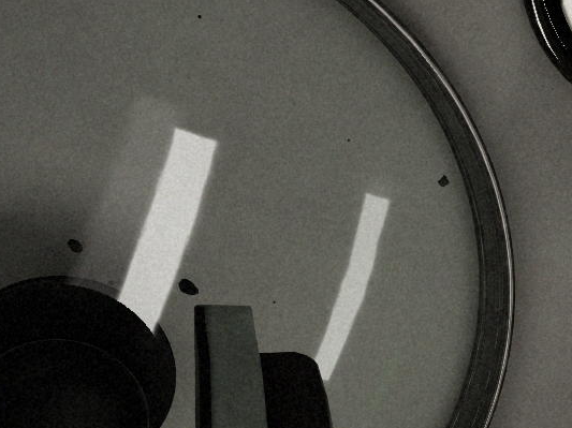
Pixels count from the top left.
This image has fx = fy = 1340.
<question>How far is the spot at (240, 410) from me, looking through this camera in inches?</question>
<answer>5.0 inches</answer>
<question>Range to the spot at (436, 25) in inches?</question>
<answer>13.7 inches</answer>
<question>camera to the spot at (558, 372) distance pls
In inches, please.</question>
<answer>15.5 inches</answer>
